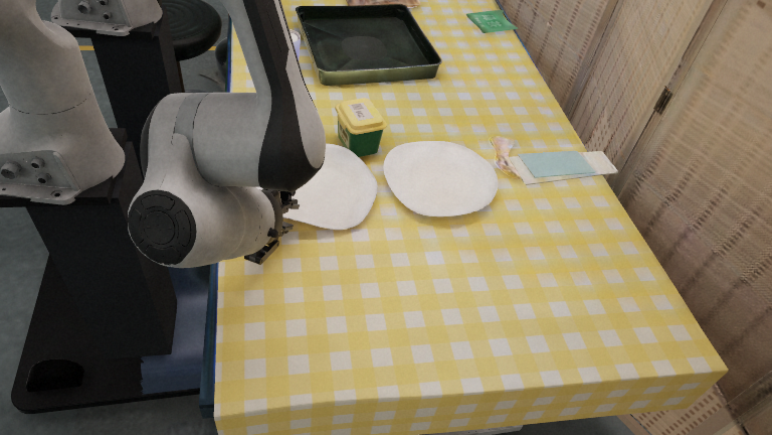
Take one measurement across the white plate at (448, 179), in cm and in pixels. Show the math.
Real span ≈ 20.0 cm
Opposite edges: (386, 178), (497, 178)
Span in pixels = 497 - 386 = 111 px
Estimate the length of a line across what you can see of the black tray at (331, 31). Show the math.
Real span ≈ 28.3 cm
Opposite edges: (306, 46), (430, 43)
Span in pixels = √((430 - 306)² + (46 - 43)²) = 124 px
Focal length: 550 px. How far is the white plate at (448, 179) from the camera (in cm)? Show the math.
Distance from the camera = focal length × real span / span in pixels = 550 × 20.0 / 111 = 99.1 cm
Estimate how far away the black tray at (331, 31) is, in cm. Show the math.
Distance from the camera = focal length × real span / span in pixels = 550 × 28.3 / 124 = 125.5 cm
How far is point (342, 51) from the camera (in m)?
1.251
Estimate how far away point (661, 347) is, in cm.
80.0
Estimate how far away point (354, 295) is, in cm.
80.2
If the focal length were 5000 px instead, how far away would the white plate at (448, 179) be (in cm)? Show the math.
Distance from the camera = focal length × real span / span in pixels = 5000 × 20.0 / 111 = 900.9 cm
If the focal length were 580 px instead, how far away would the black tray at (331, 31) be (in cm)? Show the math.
Distance from the camera = focal length × real span / span in pixels = 580 × 28.3 / 124 = 132.4 cm
